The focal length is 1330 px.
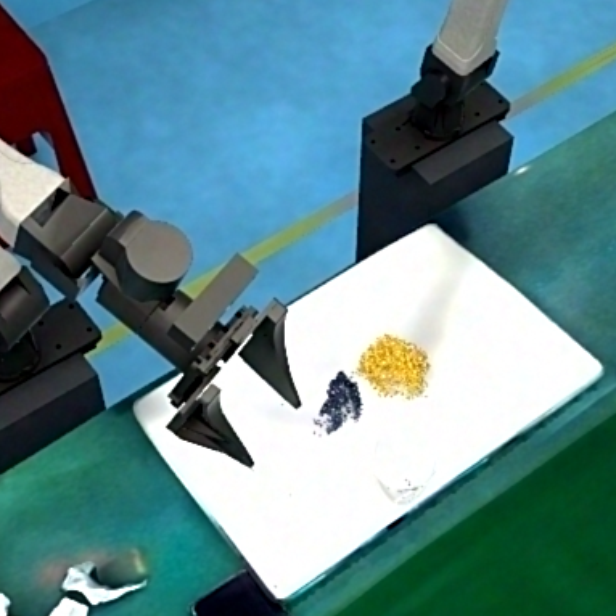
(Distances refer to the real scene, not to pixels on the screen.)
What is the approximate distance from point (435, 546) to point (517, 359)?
0.244 m

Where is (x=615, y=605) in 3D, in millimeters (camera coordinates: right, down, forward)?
(312, 302, 1329)

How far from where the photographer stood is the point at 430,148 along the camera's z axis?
5.541 feet

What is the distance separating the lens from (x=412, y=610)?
1.328 m

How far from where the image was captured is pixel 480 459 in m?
1.408

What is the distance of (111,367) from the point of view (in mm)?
2404

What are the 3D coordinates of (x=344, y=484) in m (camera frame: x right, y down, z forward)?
(0.039, 0.185, 1.390)

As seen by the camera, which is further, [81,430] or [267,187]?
[267,187]

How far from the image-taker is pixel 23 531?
54.41 inches

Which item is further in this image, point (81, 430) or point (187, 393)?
point (81, 430)

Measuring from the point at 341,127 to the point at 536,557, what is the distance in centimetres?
153.7

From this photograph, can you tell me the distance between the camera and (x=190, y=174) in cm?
267.7

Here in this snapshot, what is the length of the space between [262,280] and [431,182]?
0.890 m

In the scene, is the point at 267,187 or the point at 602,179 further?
the point at 267,187

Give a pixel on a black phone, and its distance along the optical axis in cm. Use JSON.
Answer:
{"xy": [229, 610], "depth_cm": 131.6}

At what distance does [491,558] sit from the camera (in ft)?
4.465

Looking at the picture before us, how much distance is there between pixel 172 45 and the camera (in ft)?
9.498

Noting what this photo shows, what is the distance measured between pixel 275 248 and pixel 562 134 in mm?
663
